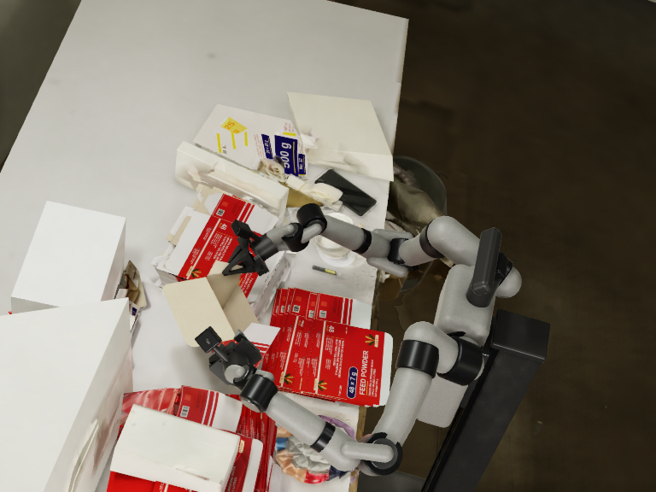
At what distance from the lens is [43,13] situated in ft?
14.282

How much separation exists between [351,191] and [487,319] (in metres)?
0.904

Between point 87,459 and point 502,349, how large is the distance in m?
0.950

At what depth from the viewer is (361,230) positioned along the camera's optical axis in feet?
9.799

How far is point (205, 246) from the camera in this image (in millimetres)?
3110

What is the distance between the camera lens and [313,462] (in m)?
2.826

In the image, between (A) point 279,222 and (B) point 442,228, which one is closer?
(B) point 442,228

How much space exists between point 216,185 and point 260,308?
0.407m

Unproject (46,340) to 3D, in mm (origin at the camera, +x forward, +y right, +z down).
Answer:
(2539, -598, 201)

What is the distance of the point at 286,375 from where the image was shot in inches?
117.18

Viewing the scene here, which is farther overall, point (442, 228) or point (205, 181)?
point (205, 181)

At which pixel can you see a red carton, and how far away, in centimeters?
[342, 355], 303.6 centimeters

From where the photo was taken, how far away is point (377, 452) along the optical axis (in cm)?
243.3

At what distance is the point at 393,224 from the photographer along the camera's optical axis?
12.098ft

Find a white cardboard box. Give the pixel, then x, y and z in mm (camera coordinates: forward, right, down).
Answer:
(191, 450), at (2559, -292, 438)

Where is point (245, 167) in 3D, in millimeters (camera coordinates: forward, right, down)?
(3428, -236, -224)

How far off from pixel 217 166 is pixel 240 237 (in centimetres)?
38.6

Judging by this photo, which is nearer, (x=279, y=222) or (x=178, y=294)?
(x=178, y=294)

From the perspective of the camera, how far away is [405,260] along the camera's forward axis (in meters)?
3.001
